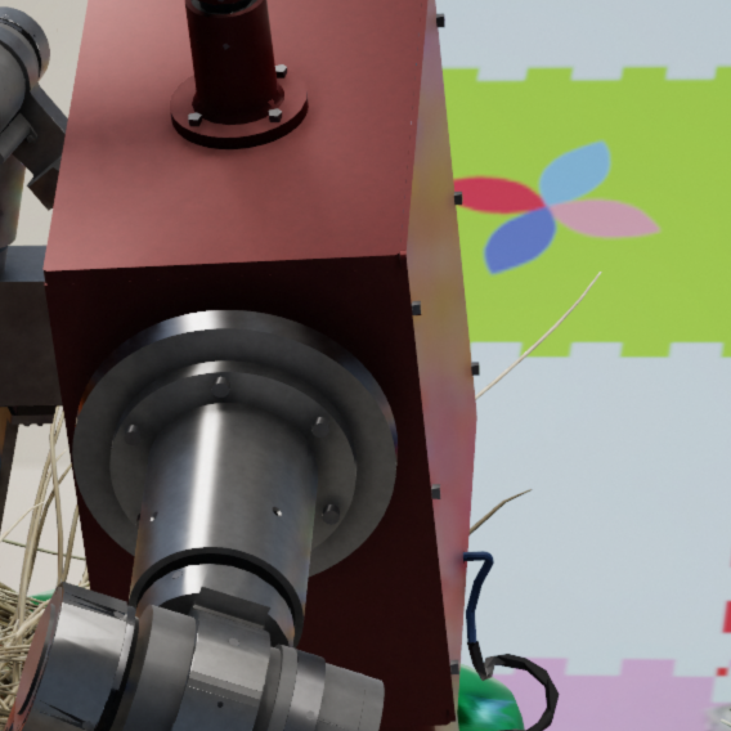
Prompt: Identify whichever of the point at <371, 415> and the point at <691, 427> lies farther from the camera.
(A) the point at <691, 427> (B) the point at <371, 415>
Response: (A)

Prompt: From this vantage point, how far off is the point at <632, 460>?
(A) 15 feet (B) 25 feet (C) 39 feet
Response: (A)

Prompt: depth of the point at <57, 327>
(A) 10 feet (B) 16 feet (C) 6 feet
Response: (A)

